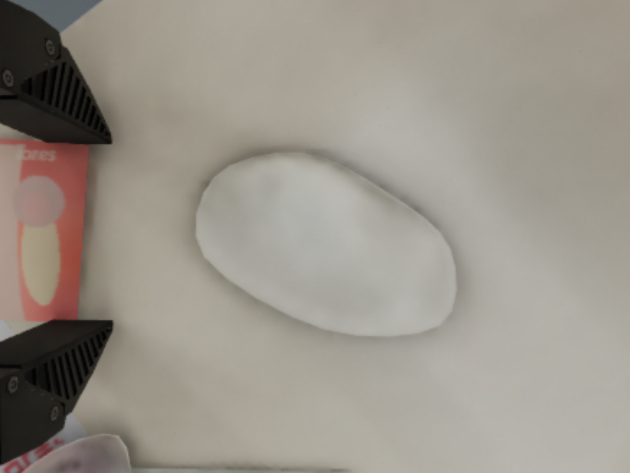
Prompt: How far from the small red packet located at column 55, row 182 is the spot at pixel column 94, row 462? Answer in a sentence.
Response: The real-world distance between the spot at pixel column 94, row 462 and the small red packet located at column 55, row 182 is approximately 11.6 centimetres.

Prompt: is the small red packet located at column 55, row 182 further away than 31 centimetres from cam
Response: no

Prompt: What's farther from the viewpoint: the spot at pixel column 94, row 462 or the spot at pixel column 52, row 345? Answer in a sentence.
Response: In this photo, of the spot at pixel column 94, row 462 and the spot at pixel column 52, row 345, the more distant one is the spot at pixel column 94, row 462.

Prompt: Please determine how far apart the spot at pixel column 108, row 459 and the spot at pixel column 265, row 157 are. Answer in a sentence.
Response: As the crow flies, the spot at pixel column 108, row 459 to the spot at pixel column 265, row 157 is 13.9 centimetres.

